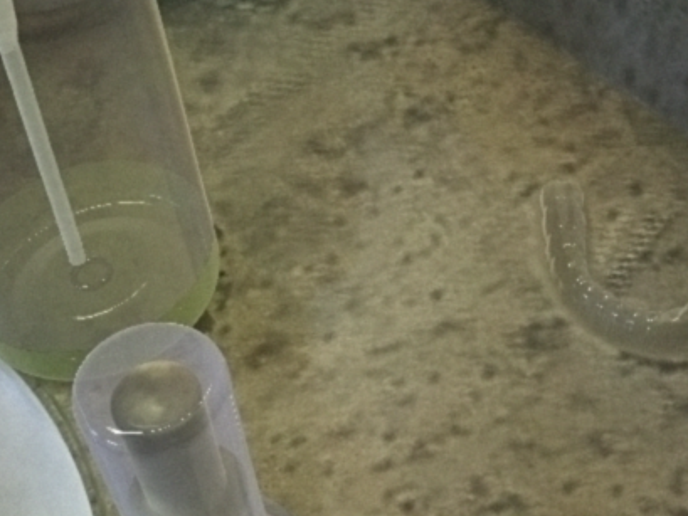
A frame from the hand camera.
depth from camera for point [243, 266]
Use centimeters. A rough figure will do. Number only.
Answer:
31
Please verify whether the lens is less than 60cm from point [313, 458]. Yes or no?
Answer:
yes
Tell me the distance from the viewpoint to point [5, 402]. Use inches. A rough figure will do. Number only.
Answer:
13
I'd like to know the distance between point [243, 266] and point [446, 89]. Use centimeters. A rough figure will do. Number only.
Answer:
11
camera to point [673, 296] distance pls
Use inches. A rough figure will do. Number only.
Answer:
11
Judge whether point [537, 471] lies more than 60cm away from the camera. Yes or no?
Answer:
no
